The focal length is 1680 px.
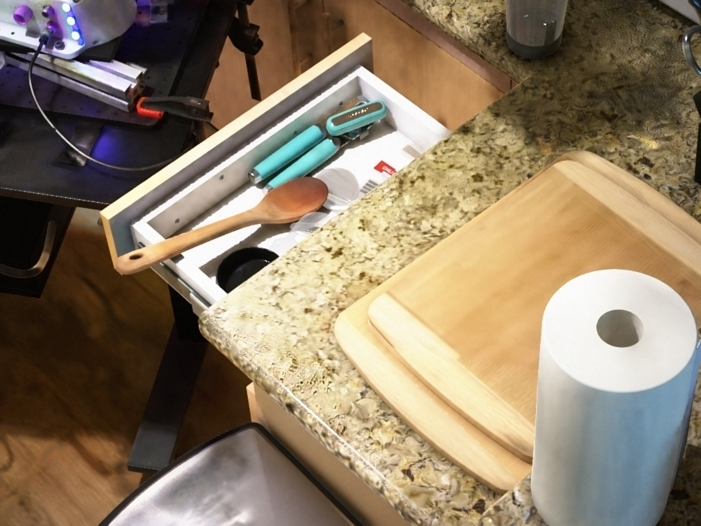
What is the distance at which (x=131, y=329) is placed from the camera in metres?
3.061

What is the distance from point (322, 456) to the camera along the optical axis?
2.064m

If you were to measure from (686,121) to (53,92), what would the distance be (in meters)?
0.887

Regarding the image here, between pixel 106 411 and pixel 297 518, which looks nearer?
pixel 297 518

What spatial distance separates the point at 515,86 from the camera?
7.304ft

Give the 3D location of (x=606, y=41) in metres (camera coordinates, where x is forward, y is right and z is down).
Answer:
(2.267, 0.345, -0.299)

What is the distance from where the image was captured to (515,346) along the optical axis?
6.308 feet

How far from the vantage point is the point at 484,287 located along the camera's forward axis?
1976mm

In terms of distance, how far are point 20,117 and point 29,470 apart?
75.7 centimetres

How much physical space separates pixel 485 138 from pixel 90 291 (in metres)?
1.176

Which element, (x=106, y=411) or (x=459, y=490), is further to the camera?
(x=106, y=411)

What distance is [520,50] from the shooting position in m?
2.244

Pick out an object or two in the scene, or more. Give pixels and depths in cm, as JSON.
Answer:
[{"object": "wooden spoon", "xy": [299, 194], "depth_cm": 227.3}, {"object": "paper towel roll", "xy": [606, 398], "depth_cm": 145.9}]

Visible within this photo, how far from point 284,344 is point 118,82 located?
1.831 ft

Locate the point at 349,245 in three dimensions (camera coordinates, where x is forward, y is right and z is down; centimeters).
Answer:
(206.6, -0.1, -2.1)

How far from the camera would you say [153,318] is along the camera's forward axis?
3074mm

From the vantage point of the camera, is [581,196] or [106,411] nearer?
[581,196]

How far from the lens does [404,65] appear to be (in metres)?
2.533
